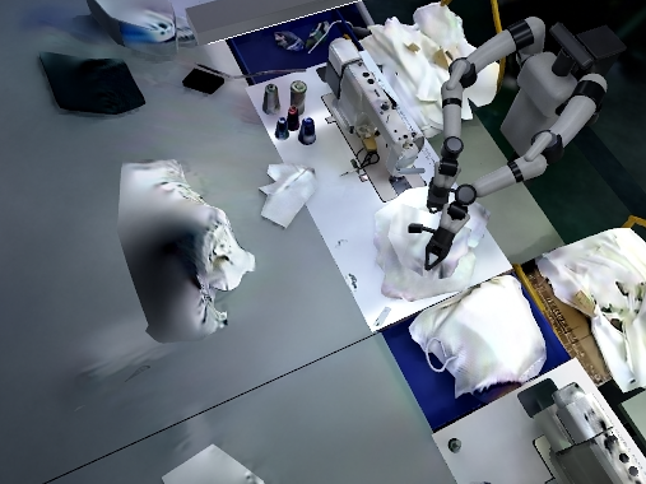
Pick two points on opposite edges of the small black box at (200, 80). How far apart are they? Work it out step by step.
True size ≈ 13.4 cm
Opposite edges: (187, 76), (220, 87)
Apparent size = sqrt((220 - 187)^2 + (87 - 76)^2) = 35 px
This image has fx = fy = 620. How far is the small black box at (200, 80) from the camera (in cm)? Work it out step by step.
Distance from the camera = focal length * true size / apparent size = 620 * 13.4 / 35 = 237.4 cm
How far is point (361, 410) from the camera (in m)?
1.801
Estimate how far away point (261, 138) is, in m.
2.293
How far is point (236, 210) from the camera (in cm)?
212.6
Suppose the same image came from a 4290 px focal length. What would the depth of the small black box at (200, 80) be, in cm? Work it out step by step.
Distance from the camera = focal length * true size / apparent size = 4290 * 13.4 / 35 = 1642.5 cm
